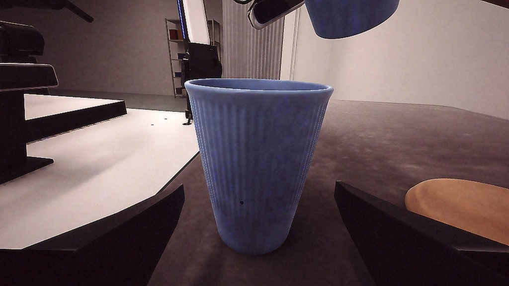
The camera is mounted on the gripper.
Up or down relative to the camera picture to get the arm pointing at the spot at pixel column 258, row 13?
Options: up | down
up
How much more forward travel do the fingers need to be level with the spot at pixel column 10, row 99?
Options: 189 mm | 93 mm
93 mm
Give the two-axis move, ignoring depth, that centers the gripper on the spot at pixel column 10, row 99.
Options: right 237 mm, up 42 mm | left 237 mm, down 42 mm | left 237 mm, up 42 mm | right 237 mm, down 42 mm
left 237 mm, up 42 mm
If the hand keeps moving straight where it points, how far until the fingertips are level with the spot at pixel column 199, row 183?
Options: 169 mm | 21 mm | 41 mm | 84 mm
84 mm
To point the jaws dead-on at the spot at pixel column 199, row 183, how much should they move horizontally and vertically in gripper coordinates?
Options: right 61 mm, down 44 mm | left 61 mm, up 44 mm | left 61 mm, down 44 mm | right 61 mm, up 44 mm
left 61 mm, down 44 mm
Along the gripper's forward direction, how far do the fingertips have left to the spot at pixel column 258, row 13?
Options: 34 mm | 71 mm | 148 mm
148 mm
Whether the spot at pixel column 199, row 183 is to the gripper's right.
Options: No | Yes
No
